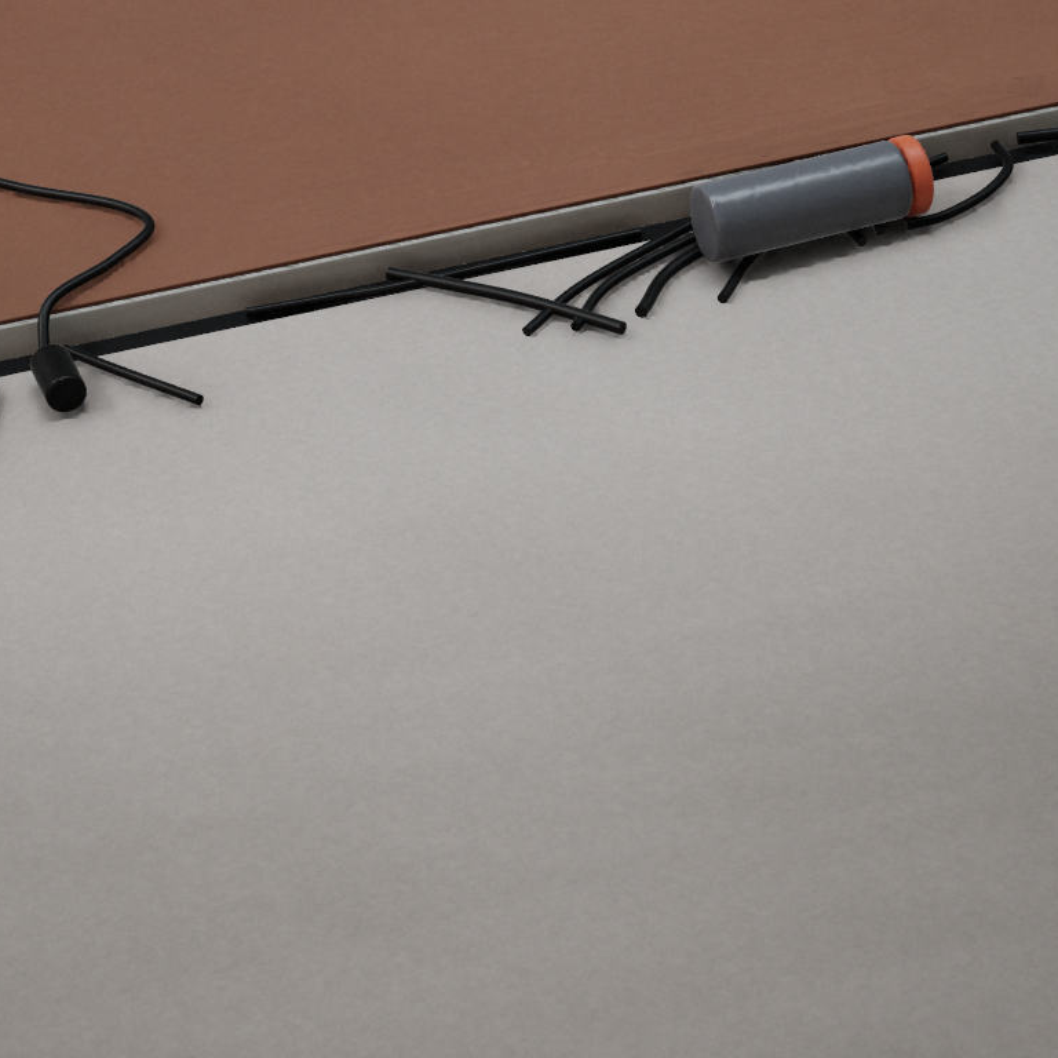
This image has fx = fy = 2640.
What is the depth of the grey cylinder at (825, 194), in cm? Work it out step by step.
Physical size: about 9.4 cm
Opposite edges: (693, 226), (930, 170)
Size in the image = sqrt((930 - 693)^2 + (226 - 170)^2) = 244 px
Depth = focal length * physical size / size in the image = 2640 * 9.4 / 244 = 101.7 cm
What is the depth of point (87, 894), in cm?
76.2
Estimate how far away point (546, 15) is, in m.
1.192
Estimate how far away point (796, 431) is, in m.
0.919
